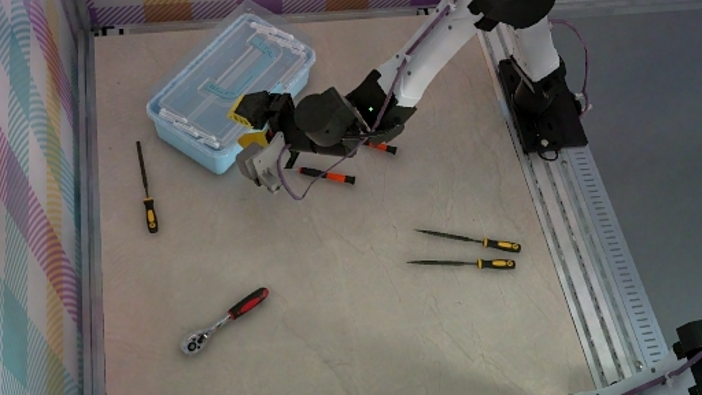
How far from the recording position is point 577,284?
127.5 centimetres

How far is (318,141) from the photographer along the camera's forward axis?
44.05 inches

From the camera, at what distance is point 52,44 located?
1.258 m

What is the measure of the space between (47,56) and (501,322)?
2.605ft

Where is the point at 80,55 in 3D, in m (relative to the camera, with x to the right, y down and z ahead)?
(-0.484, -0.254, 1.434)

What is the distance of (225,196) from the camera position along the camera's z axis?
128.9 centimetres

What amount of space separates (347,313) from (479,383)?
0.717 feet

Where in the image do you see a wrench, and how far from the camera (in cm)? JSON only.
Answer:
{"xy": [254, 298], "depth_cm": 118.5}

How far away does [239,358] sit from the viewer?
115.6 cm

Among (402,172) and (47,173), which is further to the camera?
(402,172)

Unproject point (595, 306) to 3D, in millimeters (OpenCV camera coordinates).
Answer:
(386, 172, 1266)

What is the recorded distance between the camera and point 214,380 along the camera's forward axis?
3.726ft

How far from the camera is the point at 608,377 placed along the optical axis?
1.200 meters

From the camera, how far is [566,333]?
122.8 cm

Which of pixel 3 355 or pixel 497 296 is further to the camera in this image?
pixel 497 296

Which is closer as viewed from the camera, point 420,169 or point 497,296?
point 497,296

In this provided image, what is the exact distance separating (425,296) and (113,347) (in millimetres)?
467

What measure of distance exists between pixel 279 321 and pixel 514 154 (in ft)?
1.672

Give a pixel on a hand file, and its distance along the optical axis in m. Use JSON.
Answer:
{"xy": [152, 224], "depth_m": 1.239}
